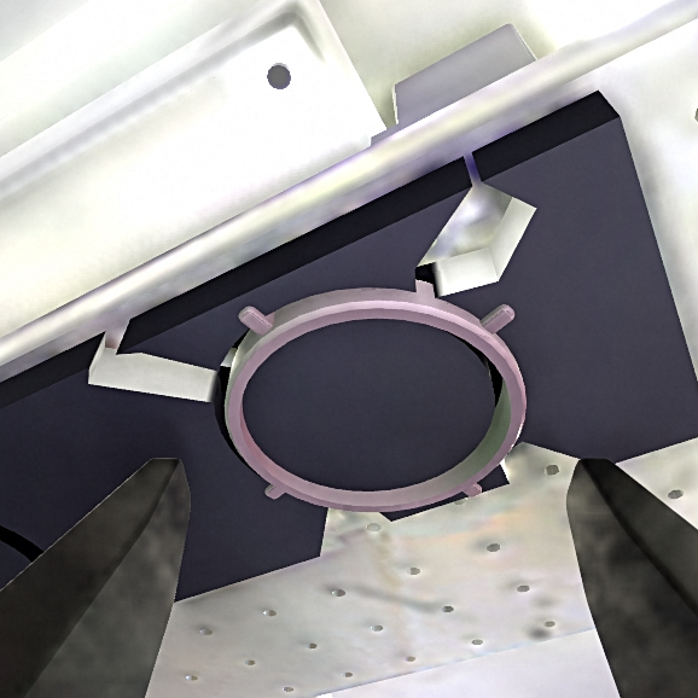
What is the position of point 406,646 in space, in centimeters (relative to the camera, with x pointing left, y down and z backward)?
(-1.5, 7.8, -17.3)

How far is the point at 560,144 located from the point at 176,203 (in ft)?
0.21

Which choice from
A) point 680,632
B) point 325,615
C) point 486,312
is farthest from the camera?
point 325,615

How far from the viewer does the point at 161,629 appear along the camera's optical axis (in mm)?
85

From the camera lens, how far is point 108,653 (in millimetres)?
70

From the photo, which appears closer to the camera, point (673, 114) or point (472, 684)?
point (673, 114)

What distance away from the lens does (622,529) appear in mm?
76

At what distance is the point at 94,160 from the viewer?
0.341 ft

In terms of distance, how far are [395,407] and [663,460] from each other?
2.27 inches

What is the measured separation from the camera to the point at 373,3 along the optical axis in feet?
0.38

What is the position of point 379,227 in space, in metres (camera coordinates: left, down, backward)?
(-0.004, -0.015, -0.083)

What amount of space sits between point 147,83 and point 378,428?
0.07 meters

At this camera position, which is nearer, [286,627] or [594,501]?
[594,501]

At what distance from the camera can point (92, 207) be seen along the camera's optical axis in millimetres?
109

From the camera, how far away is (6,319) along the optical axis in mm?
125

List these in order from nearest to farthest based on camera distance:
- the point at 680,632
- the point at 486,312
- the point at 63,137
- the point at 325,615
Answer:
the point at 680,632 → the point at 486,312 → the point at 63,137 → the point at 325,615

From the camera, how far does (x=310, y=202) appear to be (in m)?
0.09

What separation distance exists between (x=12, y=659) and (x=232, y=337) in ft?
0.16

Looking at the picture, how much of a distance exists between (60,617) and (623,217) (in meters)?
0.08

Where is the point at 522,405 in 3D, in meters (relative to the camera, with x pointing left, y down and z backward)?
(-0.026, 0.008, -0.099)

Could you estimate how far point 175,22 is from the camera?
0.387ft

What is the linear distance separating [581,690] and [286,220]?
0.23 m

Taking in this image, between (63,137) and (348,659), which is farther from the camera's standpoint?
(348,659)
